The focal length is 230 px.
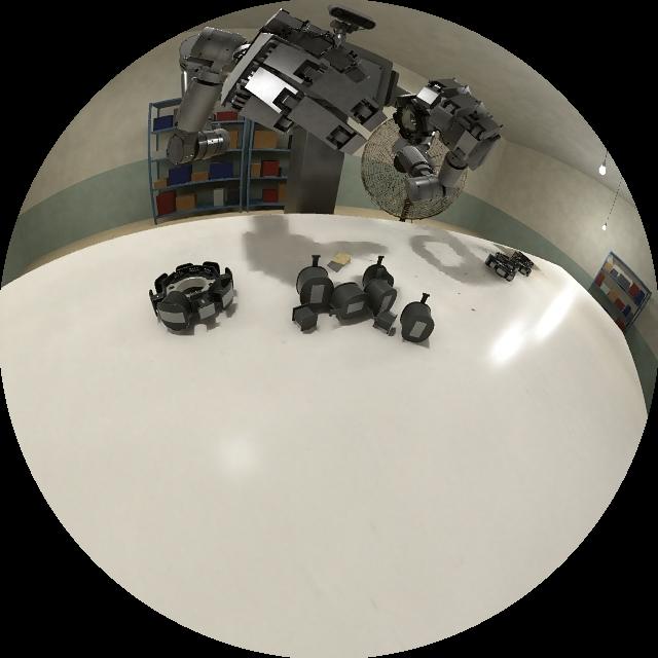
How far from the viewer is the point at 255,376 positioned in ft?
0.507

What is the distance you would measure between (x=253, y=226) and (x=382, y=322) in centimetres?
29.1

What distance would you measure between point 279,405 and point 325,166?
27.17 inches

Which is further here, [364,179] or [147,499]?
[364,179]

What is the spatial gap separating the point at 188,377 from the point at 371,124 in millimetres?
256

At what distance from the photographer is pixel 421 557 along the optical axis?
77mm

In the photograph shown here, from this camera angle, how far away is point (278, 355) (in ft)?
0.564

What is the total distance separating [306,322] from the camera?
189 millimetres

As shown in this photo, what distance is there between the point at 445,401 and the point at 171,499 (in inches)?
8.08

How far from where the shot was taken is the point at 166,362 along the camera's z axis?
145mm

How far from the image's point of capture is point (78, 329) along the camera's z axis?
13.8 cm

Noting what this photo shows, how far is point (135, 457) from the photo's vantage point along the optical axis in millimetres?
90

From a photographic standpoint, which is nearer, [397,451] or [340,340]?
[397,451]

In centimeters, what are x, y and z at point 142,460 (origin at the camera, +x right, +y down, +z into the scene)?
(-11.6, 8.1, 9.1)

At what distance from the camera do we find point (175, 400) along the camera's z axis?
0.416 feet

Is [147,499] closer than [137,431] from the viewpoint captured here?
Yes

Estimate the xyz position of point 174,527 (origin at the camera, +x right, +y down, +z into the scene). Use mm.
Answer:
(-85, 109, 70)
